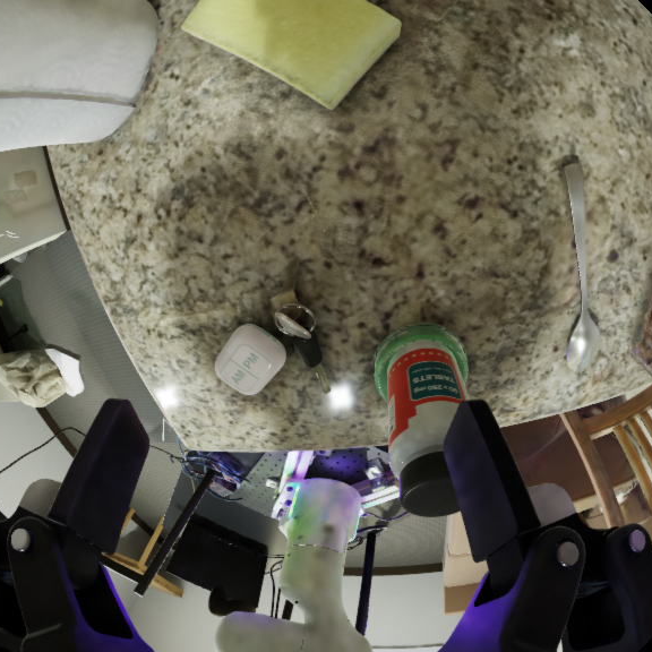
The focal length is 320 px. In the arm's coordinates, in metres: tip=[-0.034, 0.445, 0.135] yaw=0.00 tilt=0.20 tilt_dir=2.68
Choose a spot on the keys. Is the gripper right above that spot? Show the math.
Keys: at (312, 357)
Where the gripper would land: (340, 258)
Offset right in the image ≈ -0.017 m
Offset up in the image ≈ -0.072 m
Image right, in the arm's axes = (cos(yaw), sin(yaw)) = (cos(0.00), sin(0.00)) = (1.000, 0.000)
Image up, in the arm's axes = (-sin(yaw), cos(yaw)) = (0.000, 1.000)
Move = offset right × image right + offset up × image up = -0.017 × (1.000, 0.000) + (-0.072) × (0.000, 1.000) = (-0.017, -0.072) m
New position = tip + move = (-0.034, 0.445) + (-0.017, -0.072) = (-0.051, 0.373) m
Length of the move = √((-0.017)² + (-0.072)²) = 0.074 m
Lined up (within 0.02 m)? 0.074 ≥ 0.02, so no
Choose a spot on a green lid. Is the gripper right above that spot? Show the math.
Green lid: at (388, 348)
Where the gripper would land: (340, 258)
Offset right in the image ≈ 0.037 m
Offset up in the image ≈ -0.056 m
Image right, in the arm's axes = (cos(yaw), sin(yaw)) = (cos(0.00), sin(0.00)) = (1.000, 0.000)
Image up, in the arm's axes = (-sin(yaw), cos(yaw)) = (0.000, 1.000)
Move = offset right × image right + offset up × image up = 0.037 × (1.000, 0.000) + (-0.056) × (0.000, 1.000) = (0.037, -0.056) m
New position = tip + move = (-0.034, 0.445) + (0.037, -0.056) = (0.003, 0.389) m
Length of the move = √(0.037² + (-0.056)²) = 0.067 m
Lined up (within 0.02 m)? 0.067 ≥ 0.02, so no
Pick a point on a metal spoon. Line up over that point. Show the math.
Metal spoon: at (582, 341)
Where the gripper would land: (340, 258)
Offset right in the image ≈ 0.193 m
Offset up in the image ≈ -0.037 m
Image right, in the arm's axes = (cos(yaw), sin(yaw)) = (cos(0.00), sin(0.00)) = (1.000, 0.000)
Image up, in the arm's axes = (-sin(yaw), cos(yaw)) = (0.000, 1.000)
Move = offset right × image right + offset up × image up = 0.193 × (1.000, 0.000) + (-0.037) × (0.000, 1.000) = (0.193, -0.037) m
New position = tip + move = (-0.034, 0.445) + (0.193, -0.037) = (0.159, 0.408) m
Length of the move = √(0.193² + (-0.037)²) = 0.197 m
Lined up before the move (within 0.02 m)? 0.197 ≥ 0.02, so no
